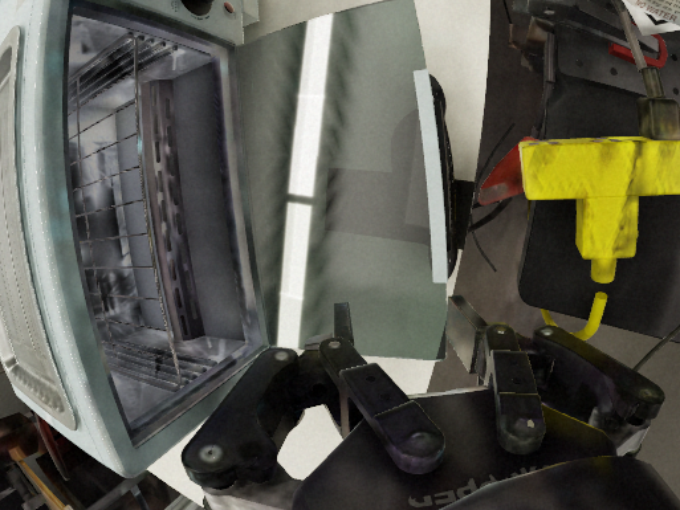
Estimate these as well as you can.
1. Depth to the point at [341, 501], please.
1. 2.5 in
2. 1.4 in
1.
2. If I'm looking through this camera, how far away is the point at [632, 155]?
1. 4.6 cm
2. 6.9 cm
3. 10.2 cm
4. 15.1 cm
4.
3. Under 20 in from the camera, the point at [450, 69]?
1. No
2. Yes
2.
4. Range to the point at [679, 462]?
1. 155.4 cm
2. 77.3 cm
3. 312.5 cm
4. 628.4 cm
2.
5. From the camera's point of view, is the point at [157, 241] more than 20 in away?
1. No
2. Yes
1.
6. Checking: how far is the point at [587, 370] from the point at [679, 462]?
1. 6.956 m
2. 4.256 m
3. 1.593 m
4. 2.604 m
3.
